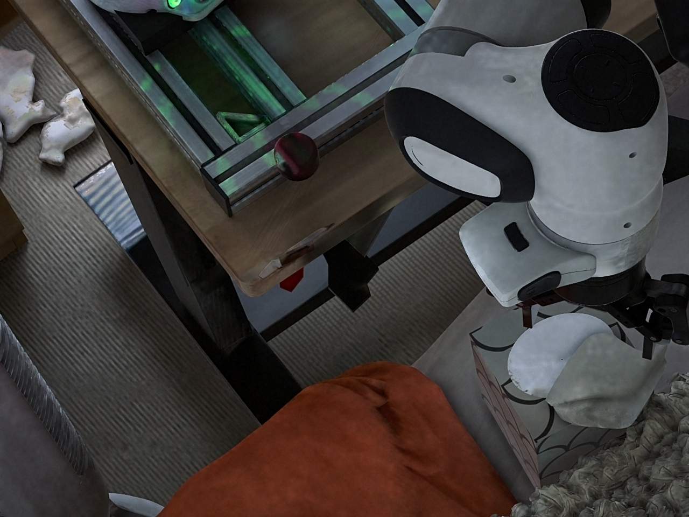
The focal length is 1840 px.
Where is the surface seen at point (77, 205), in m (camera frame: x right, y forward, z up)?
(-0.373, 2.571, 0.073)

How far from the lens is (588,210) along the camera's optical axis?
3.715ft

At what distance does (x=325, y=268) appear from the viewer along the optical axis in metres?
2.334

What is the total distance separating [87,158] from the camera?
260.7 centimetres

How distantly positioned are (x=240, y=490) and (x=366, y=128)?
0.345 metres

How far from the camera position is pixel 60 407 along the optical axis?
6.152 feet

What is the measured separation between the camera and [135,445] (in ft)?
7.829

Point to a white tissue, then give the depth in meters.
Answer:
[605,381], 1.442 meters

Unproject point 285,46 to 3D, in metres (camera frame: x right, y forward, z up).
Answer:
(-0.055, 1.713, 0.197)

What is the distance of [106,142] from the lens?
1.937 meters

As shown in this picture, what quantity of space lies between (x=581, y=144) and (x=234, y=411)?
4.501 feet

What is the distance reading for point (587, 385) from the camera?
144.9 centimetres

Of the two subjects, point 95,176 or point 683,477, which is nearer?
point 683,477

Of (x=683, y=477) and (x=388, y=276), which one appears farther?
(x=388, y=276)

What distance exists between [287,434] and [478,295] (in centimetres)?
25.0

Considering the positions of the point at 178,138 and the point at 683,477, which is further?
the point at 178,138

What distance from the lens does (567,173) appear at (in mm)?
1104

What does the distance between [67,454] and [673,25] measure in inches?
43.51
